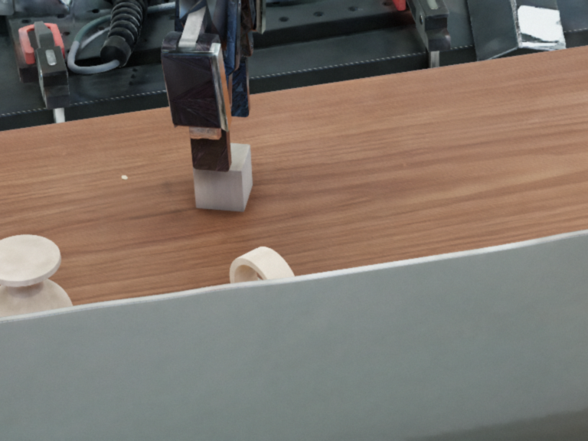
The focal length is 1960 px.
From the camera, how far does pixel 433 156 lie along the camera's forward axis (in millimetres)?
1183

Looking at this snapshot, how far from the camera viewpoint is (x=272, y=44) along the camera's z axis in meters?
1.382

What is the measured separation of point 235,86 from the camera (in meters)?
1.138

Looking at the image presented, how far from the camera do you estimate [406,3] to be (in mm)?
1392

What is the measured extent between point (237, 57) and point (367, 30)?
0.339 meters

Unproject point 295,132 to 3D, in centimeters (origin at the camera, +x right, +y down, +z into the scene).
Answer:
(0.1, -5.5, 120.9)

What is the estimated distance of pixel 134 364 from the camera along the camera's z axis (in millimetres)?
848

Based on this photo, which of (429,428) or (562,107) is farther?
(562,107)

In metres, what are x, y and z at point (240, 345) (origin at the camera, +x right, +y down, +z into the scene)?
(-0.024, 0.055, 0.854)

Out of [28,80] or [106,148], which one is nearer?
[106,148]

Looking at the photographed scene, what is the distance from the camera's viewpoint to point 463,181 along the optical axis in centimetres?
116.1

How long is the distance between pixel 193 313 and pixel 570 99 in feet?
1.540

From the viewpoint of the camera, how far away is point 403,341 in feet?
2.880

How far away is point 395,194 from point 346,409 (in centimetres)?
26.5

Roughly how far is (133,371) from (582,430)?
246 mm

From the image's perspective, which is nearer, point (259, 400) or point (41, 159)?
point (259, 400)

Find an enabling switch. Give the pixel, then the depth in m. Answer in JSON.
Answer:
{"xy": [129, 13], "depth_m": 1.345}

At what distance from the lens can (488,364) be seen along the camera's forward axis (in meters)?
0.907
